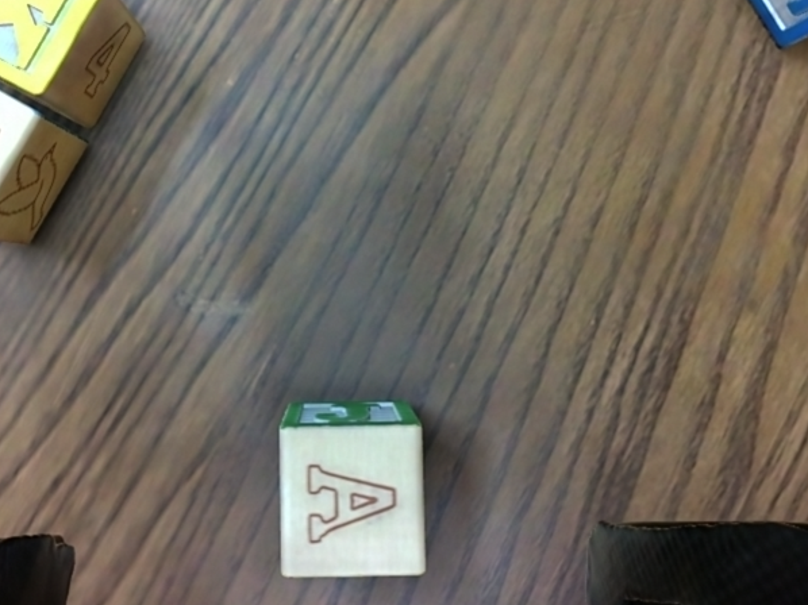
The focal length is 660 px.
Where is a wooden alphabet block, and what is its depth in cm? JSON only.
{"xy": [353, 453], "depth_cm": 13.5}
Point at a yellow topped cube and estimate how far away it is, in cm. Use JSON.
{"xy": [56, 50], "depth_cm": 13.9}
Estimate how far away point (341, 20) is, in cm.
17.1
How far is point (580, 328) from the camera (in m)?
0.166
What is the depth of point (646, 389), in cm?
16.5
